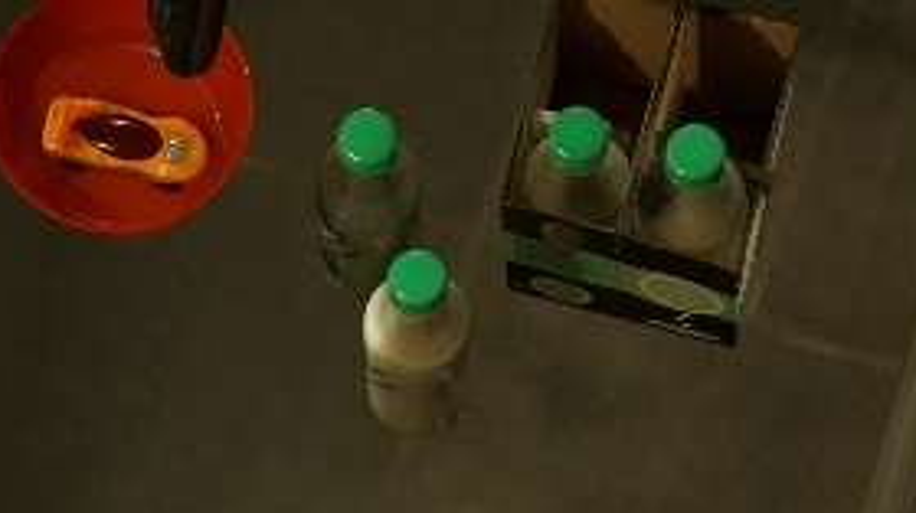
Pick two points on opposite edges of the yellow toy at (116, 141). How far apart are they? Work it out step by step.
Real size ≈ 7.2 cm
Endpoints: (45, 127), (205, 160)
Size in pixels = √((205 − 45)² + (160 − 127)²) = 163 px
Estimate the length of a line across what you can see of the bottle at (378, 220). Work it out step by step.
Real size ≈ 4.5 cm
Endpoints: (320, 223), (424, 218)
Size in pixels = √((424 − 320)² + (223 − 218)²) = 104 px
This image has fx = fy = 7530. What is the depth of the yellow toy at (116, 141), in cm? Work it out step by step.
Distance from the camera = focal length × real size / size in pixels = 7530 × 7.2 / 163 = 332.6 cm
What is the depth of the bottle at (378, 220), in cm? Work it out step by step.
Distance from the camera = focal length × real size / size in pixels = 7530 × 4.5 / 104 = 325.8 cm
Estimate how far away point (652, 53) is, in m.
3.343
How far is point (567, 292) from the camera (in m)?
3.340
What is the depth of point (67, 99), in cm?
335.9
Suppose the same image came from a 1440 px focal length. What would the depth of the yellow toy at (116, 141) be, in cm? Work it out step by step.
Distance from the camera = focal length × real size / size in pixels = 1440 × 7.2 / 163 = 63.6 cm
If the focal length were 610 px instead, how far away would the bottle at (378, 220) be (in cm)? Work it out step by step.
Distance from the camera = focal length × real size / size in pixels = 610 × 4.5 / 104 = 26.4 cm
